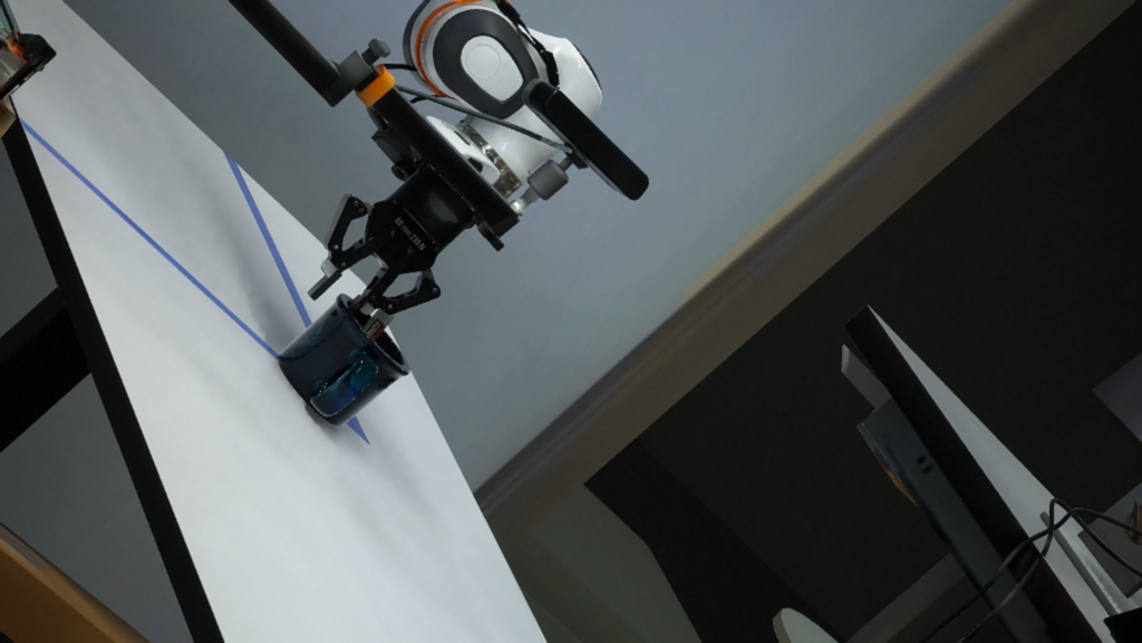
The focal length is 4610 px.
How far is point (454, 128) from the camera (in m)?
4.533
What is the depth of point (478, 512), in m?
4.861
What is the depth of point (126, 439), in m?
3.895
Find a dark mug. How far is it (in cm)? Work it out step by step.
Position in the image: (330, 380)
Edges: (308, 327), (374, 398)
Apparent span = √((374 − 308)² + (398 − 327)²) = 97 px
True span ≈ 9.6 cm
Depth = focal length × true span ÷ apparent span = 4610 × 9.6 ÷ 97 = 456.2 cm
